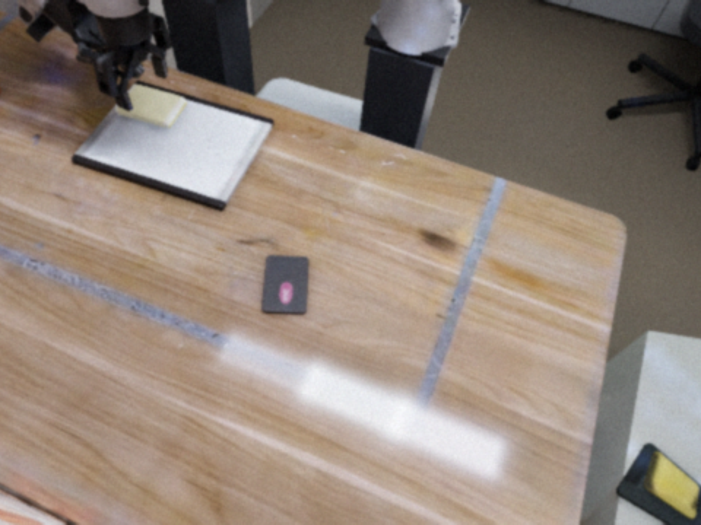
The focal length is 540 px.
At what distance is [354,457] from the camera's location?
679 mm

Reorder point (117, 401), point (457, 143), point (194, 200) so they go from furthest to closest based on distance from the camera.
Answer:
point (457, 143), point (194, 200), point (117, 401)

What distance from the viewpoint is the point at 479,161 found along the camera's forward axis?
216.3cm

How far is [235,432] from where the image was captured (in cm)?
68.3

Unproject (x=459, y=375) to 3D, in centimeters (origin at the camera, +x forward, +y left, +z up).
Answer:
(74.9, -14.8, -15.5)

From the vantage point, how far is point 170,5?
121.0cm

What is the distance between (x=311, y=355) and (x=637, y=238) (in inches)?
66.43

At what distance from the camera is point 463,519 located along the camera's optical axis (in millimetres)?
651

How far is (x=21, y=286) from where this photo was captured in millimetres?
767

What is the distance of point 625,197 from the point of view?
6.943 feet

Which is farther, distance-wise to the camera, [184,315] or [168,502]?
[184,315]

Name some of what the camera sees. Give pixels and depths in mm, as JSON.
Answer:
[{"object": "thin black rectangular block", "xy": [276, 289], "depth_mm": 790}, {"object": "small whiteboard", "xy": [196, 168], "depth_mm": 895}, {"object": "pale yellow sponge", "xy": [159, 111], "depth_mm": 934}]

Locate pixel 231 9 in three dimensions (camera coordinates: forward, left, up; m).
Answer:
(1.243, 0.277, 0.588)

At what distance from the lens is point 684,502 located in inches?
47.60

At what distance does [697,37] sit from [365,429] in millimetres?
1979

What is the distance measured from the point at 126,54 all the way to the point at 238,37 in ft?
1.954

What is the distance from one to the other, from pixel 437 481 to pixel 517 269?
350 millimetres

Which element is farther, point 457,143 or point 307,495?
point 457,143
